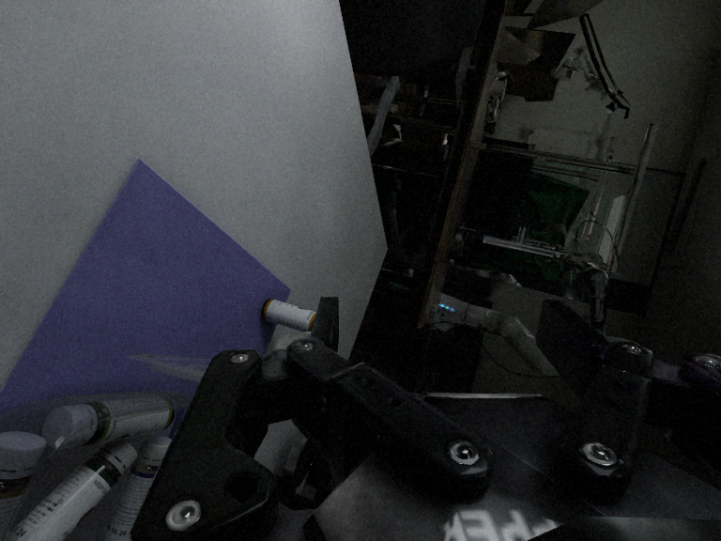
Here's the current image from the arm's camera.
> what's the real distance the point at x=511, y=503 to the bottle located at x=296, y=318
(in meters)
0.332 metres
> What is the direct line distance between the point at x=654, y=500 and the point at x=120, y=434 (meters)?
0.256 metres
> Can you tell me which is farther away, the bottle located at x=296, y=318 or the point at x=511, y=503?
the bottle located at x=296, y=318
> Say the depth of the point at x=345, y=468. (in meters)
0.100 metres
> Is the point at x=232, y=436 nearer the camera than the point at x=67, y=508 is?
yes
